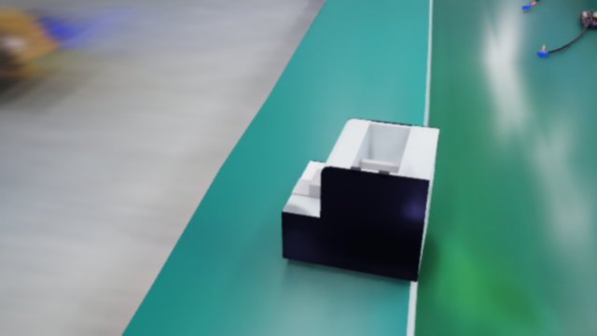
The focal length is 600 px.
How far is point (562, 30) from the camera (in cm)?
162.9
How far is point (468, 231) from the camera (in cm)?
84.2
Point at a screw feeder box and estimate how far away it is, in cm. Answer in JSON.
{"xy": [381, 189], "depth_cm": 67.3}
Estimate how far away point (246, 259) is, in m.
0.783
